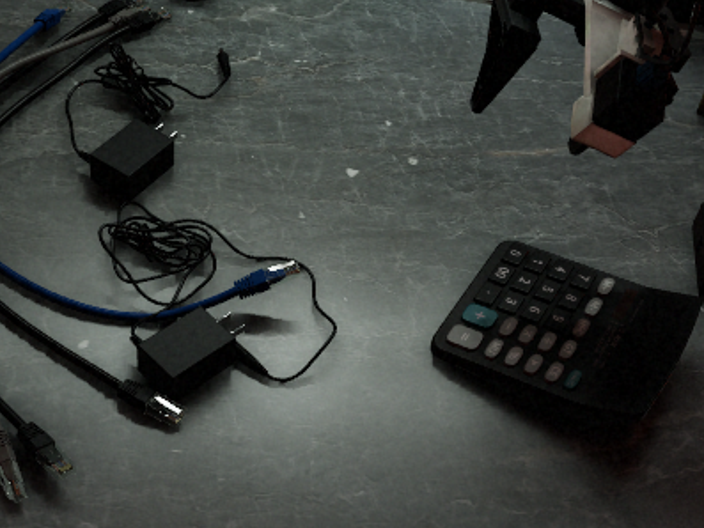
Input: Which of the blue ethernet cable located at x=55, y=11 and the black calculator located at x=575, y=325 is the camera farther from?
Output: blue ethernet cable
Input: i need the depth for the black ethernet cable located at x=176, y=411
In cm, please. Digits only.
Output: 75.4
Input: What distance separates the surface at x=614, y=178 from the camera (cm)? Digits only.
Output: 95.2
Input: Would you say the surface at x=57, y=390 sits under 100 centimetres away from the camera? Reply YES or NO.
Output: YES
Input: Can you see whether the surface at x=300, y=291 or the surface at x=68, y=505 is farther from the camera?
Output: surface at x=300, y=291
